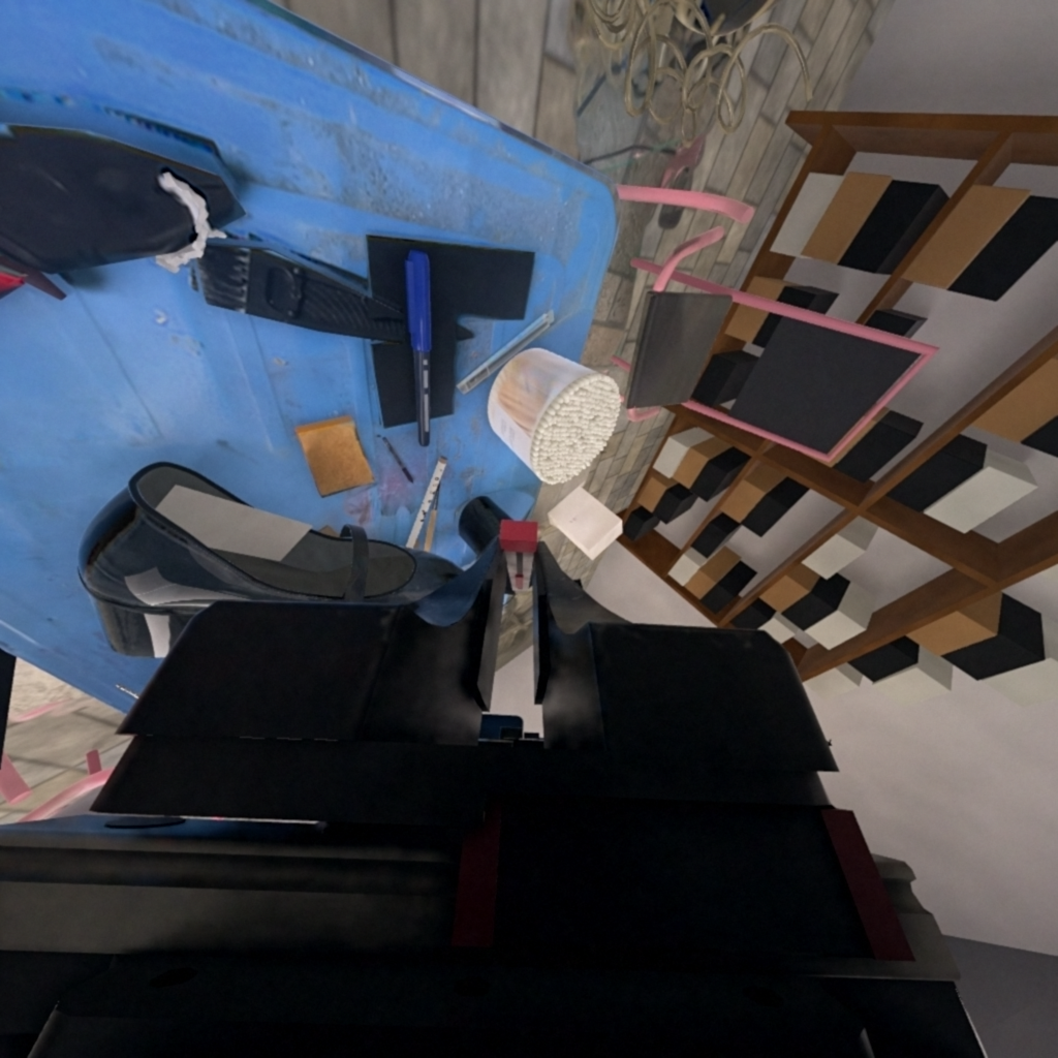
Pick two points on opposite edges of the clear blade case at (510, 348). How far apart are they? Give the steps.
True size ≈ 9.7 cm
Edges: (460, 390), (548, 318)
Apparent size = √((548 - 460)² + (390 - 318)²) = 114 px
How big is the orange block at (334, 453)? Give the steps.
True size ≈ 5.4 cm
Edges: (323, 421), (347, 489)
Apparent size = √((347 - 323)² + (489 - 421)²) = 72 px
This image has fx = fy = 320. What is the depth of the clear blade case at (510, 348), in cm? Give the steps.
Depth = focal length × true size / apparent size = 320 × 9.7 / 114 = 27.2 cm
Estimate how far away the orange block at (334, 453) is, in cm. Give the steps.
Depth = focal length × true size / apparent size = 320 × 5.4 / 72 = 24.0 cm
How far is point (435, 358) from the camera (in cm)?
23.5
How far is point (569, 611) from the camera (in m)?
0.075
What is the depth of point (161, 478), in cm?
17.5
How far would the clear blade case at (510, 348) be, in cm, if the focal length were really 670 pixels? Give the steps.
Depth = focal length × true size / apparent size = 670 × 9.7 / 114 = 57.0 cm
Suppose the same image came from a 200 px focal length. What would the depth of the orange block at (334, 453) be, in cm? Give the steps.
Depth = focal length × true size / apparent size = 200 × 5.4 / 72 = 15.0 cm
